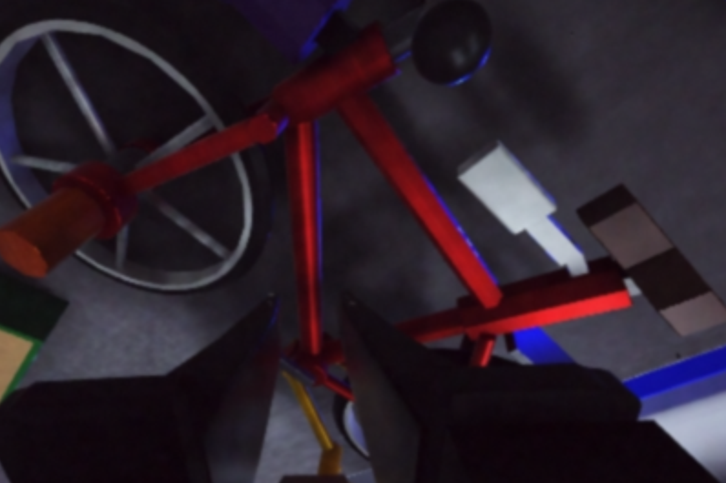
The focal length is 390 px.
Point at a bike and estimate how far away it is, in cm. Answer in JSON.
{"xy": [447, 59], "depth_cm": 5.0}
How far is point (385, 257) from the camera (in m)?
0.167
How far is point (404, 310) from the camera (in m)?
0.187
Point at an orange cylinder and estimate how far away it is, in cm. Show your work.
Position in the image: (22, 243)
Edges: (33, 206), (67, 256)
Size in pixels = √((67 - 33)² + (256 - 206)²) = 60 px
True size ≈ 1.5 cm
Distance from the camera = focal length · true size / size in pixels = 390 · 1.5 / 60 = 9.8 cm
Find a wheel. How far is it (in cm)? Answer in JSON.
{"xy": [37, 24], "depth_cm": 9.8}
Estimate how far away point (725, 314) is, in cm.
9.1
